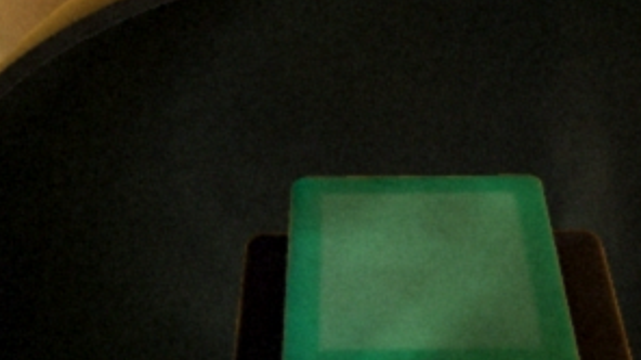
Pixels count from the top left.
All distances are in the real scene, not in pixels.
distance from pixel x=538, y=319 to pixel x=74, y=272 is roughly 14.7 centimeters
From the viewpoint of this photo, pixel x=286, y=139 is 23.1 centimeters away.
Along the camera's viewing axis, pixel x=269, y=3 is 20.7 centimeters out.
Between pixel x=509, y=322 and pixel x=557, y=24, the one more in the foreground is pixel x=509, y=322.
